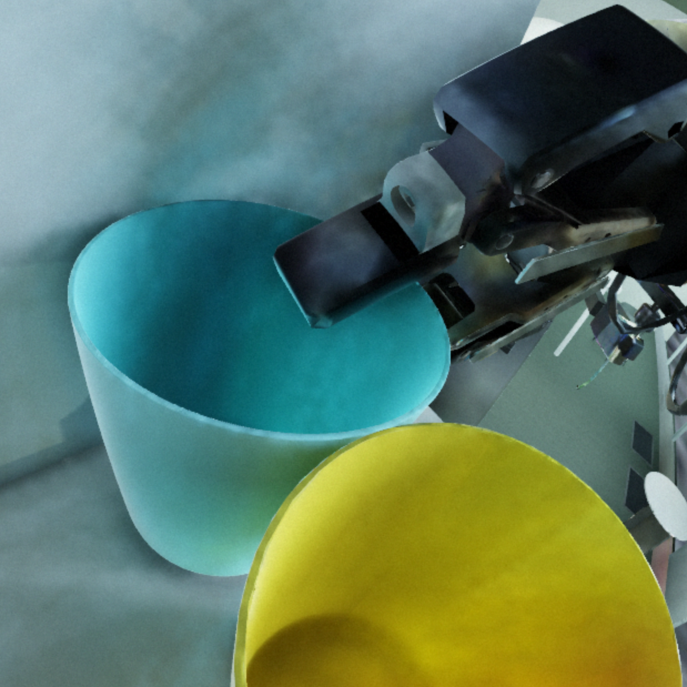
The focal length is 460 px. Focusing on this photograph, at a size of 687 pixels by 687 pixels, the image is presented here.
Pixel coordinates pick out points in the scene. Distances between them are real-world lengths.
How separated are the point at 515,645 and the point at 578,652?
0.060ft

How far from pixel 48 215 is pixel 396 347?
0.284 ft

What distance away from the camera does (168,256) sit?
0.364ft

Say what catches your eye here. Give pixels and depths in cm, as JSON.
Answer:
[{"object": "yellow cup", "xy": [502, 602], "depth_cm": 9.0}]

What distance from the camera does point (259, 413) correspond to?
15.4 cm

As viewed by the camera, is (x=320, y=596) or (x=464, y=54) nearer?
(x=320, y=596)

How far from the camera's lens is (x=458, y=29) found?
120 mm

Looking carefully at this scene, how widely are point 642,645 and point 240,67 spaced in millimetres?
143

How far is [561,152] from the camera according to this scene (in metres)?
0.075

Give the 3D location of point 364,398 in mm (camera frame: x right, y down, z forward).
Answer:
(6, 15, 123)

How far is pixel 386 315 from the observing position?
0.385 ft

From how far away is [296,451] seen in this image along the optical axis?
0.064 m

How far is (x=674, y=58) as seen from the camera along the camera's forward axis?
0.069m

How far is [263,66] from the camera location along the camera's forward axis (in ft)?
0.310

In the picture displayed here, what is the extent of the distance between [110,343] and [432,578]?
97 mm

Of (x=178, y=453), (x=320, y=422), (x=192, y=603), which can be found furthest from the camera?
(x=320, y=422)

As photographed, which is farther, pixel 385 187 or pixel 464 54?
pixel 464 54

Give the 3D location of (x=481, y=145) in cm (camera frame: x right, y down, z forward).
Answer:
(2.8, -4.0, 8.5)
